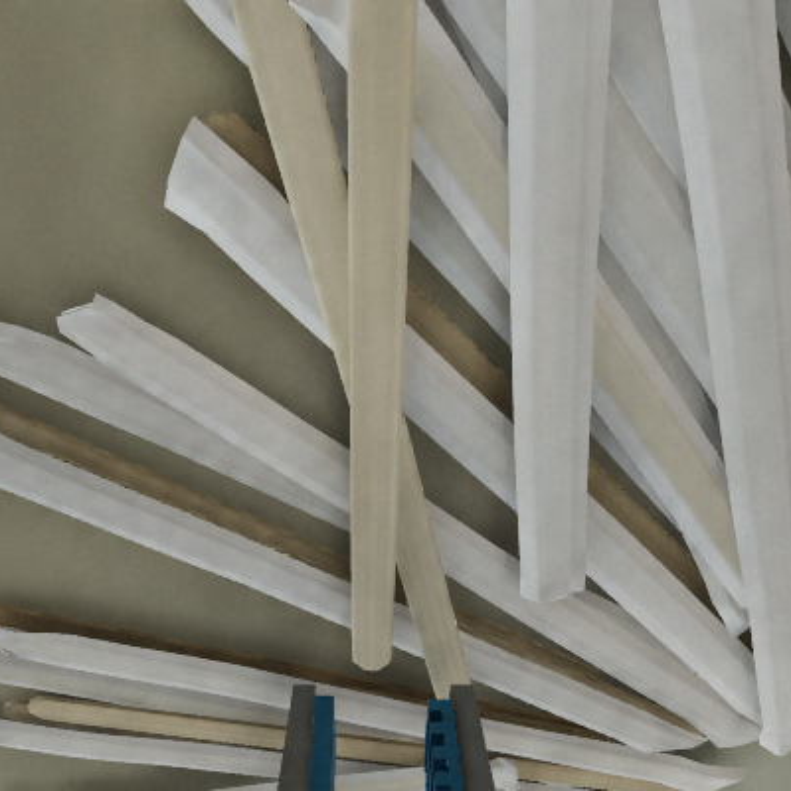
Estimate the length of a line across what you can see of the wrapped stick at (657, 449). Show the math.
Actual size ~ 1.0 cm
Edges: (635, 464), (697, 423)
Size in the image = sqrt((697 - 635)**2 + (464 - 423)**2) = 74 px
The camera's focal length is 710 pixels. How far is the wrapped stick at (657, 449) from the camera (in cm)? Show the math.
Distance = focal length * actual size / size in the image = 710 * 1.0 / 74 = 9.6 cm
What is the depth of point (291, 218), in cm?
8.6
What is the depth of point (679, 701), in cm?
13.7
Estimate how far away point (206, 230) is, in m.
0.087
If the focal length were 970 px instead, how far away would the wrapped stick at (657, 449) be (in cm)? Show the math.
Distance = focal length * actual size / size in the image = 970 * 1.0 / 74 = 13.1 cm
